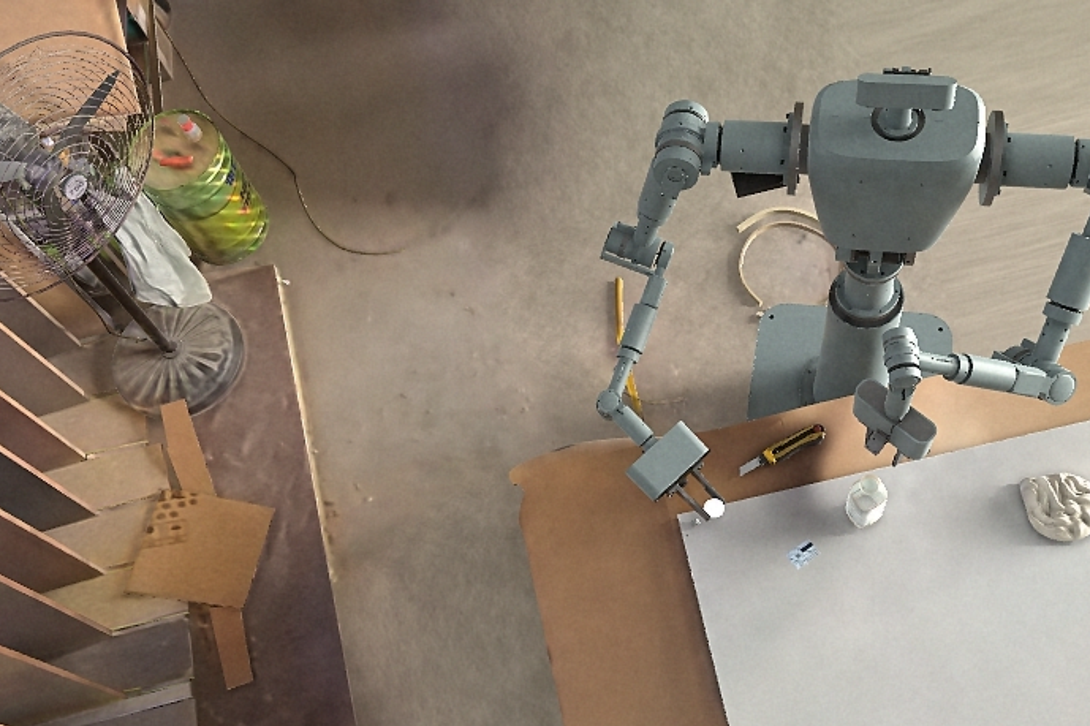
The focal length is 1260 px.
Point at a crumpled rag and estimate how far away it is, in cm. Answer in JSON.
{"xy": [1070, 518], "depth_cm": 251.2}
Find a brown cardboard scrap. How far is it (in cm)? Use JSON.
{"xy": [215, 536], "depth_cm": 365.5}
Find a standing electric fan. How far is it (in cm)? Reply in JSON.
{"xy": [211, 355], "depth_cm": 383.9}
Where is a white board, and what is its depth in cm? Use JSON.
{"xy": [921, 592], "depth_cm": 253.6}
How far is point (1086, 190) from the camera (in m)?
2.286
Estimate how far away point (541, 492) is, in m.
2.846
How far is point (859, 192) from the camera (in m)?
2.244
